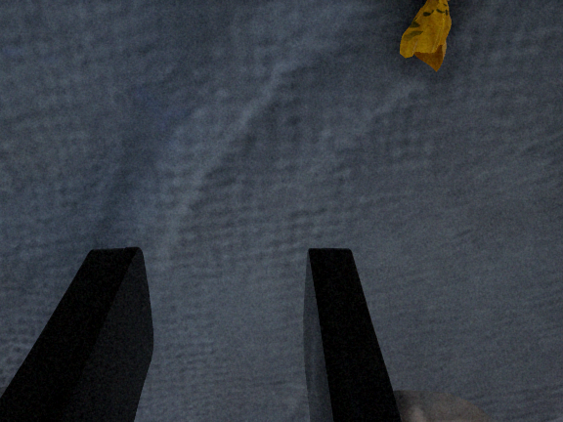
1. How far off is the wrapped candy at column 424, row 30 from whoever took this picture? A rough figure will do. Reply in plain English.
About 11cm.
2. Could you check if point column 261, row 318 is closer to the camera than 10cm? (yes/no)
No.
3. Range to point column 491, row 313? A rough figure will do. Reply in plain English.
That's 17cm.
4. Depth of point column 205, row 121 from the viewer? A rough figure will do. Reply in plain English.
The depth is 12cm.
